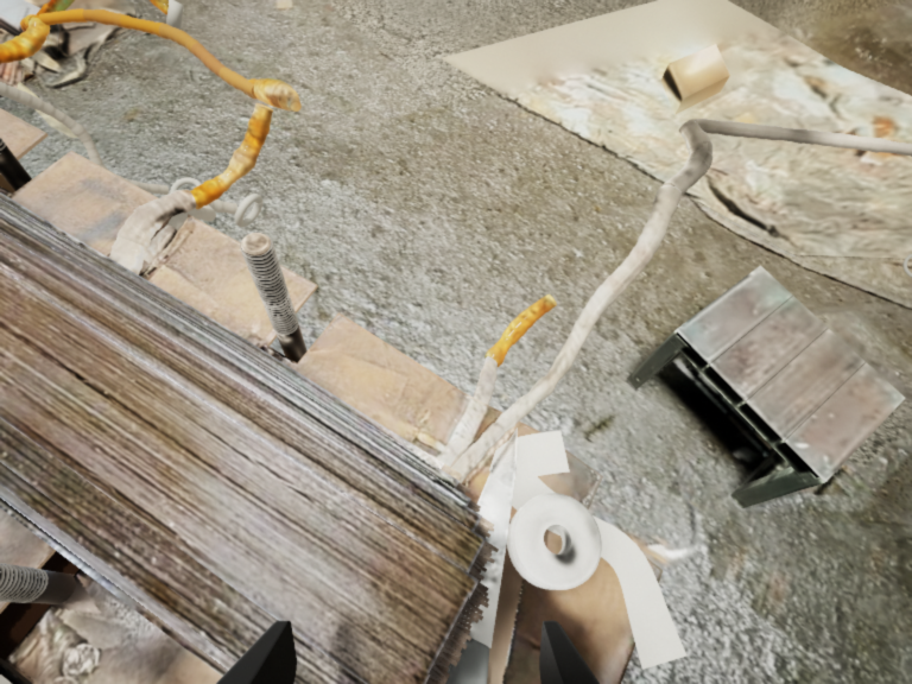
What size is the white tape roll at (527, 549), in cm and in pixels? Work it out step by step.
Actual size ≈ 3.9 cm
Opposite edges: (522, 575), (587, 510)
Size in the image = √((587 − 522)² + (575 − 510)²) = 92 px
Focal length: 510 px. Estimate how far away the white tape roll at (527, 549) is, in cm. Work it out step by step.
Depth = focal length × actual size / size in the image = 510 × 3.9 / 92 = 21.6 cm
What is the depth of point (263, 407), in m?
0.171
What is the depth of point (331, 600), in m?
0.139
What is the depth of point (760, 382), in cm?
62.6
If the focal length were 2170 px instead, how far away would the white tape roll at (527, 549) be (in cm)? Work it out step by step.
Depth = focal length × actual size / size in the image = 2170 × 3.9 / 92 = 92.0 cm
